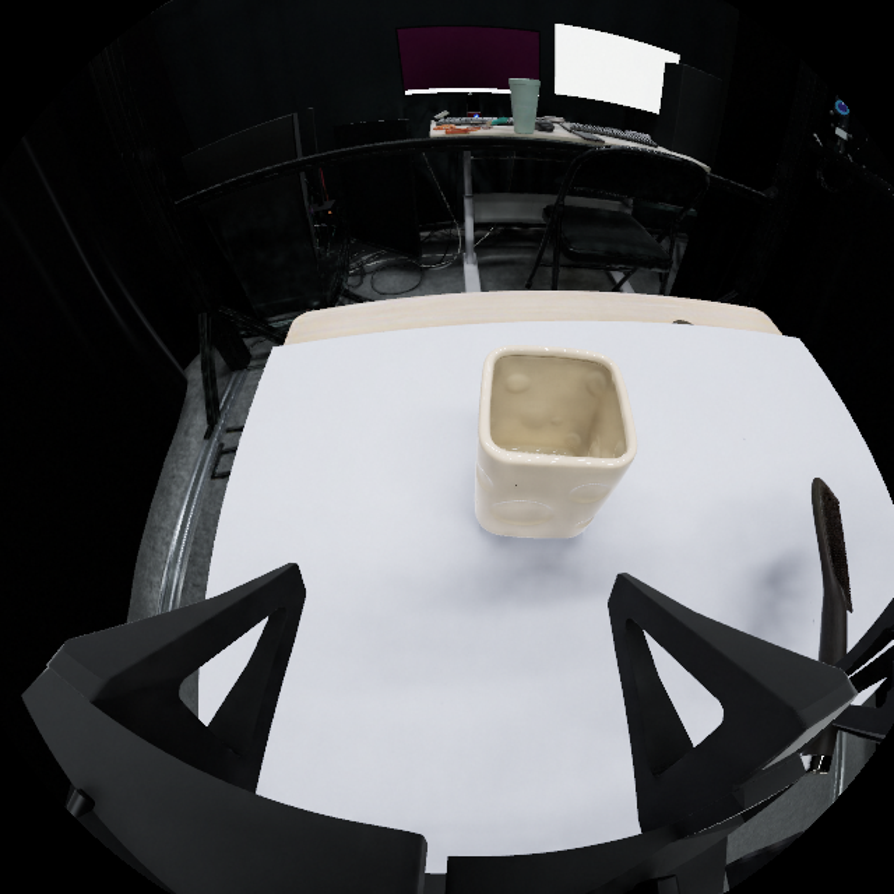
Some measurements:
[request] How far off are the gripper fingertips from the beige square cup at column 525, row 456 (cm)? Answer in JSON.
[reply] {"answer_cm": 7.9}
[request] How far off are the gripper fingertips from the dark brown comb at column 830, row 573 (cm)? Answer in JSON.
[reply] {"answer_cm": 22.6}
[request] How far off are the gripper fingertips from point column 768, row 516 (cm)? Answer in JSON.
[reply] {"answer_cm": 32.6}
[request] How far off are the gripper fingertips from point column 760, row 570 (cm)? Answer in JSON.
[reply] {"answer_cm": 29.3}
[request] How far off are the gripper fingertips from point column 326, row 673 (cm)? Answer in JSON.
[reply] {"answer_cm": 17.4}
